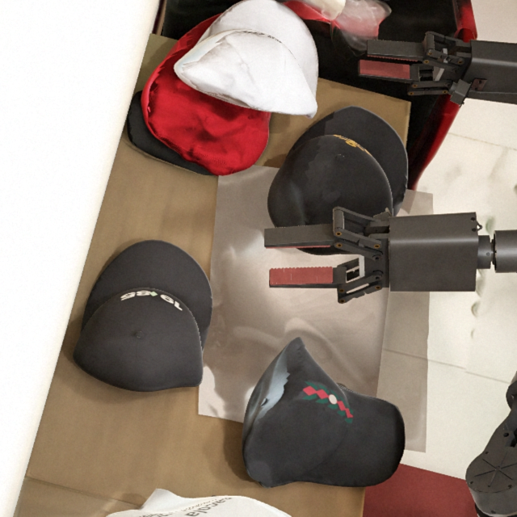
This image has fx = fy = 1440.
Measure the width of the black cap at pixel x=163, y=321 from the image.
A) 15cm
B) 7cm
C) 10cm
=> A)
